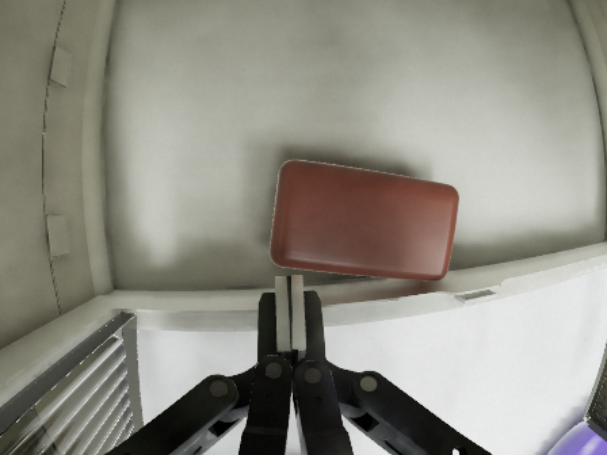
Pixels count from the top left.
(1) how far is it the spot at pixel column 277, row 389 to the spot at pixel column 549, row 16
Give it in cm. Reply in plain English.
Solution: It comes to 36.9 cm.
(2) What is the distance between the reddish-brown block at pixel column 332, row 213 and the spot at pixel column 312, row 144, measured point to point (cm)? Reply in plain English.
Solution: Somewhere around 5.4 cm.
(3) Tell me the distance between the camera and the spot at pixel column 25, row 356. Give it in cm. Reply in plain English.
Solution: Close to 7.1 cm.
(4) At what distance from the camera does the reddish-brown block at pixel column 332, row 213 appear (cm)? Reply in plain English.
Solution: Approximately 14.2 cm.
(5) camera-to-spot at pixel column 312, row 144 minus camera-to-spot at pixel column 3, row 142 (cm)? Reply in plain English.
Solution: Approximately 9.5 cm.
